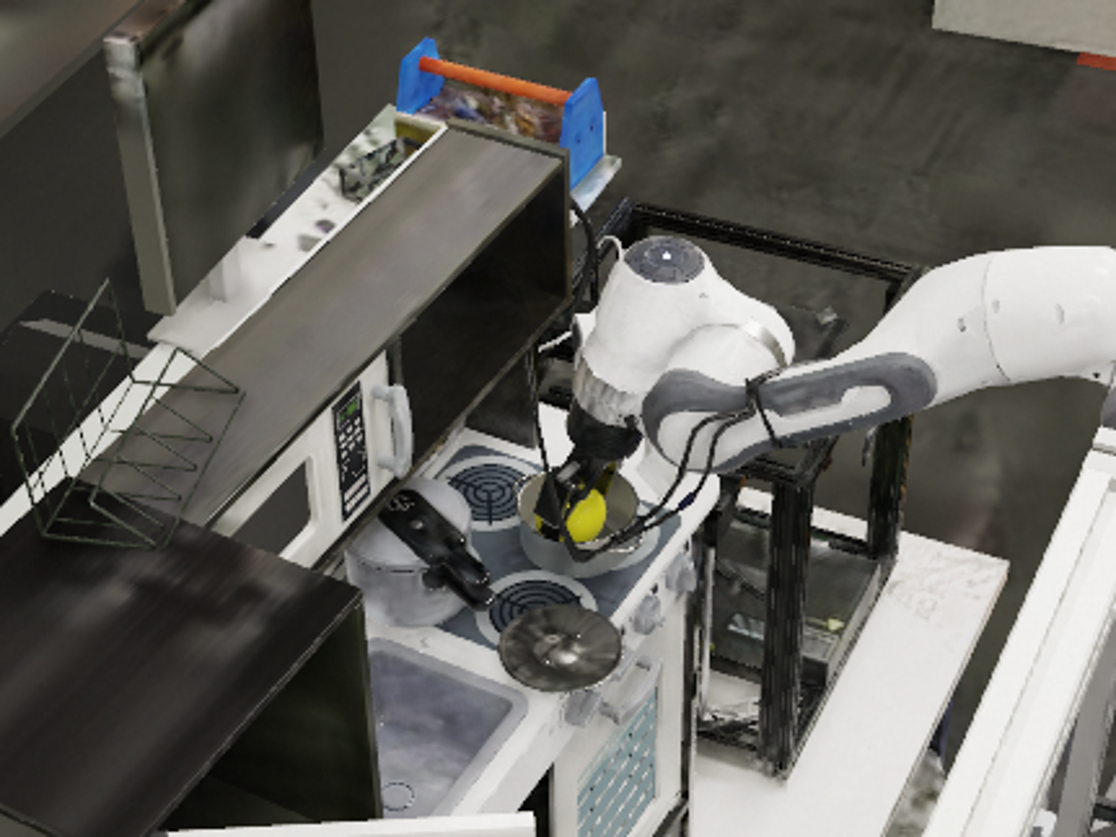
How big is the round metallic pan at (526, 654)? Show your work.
True size ≈ 12.0 cm
Edges: (497, 649), (624, 649)
Size in pixels = 624 − 497 = 127 px
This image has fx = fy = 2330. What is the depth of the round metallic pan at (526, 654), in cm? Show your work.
Depth = focal length × true size ÷ size in pixels = 2330 × 12.0 ÷ 127 = 220.2 cm
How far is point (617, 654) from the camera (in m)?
2.19
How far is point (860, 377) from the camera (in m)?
1.93
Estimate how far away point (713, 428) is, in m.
1.99
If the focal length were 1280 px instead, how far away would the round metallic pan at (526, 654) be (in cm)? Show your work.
Depth = focal length × true size ÷ size in pixels = 1280 × 12.0 ÷ 127 = 120.9 cm
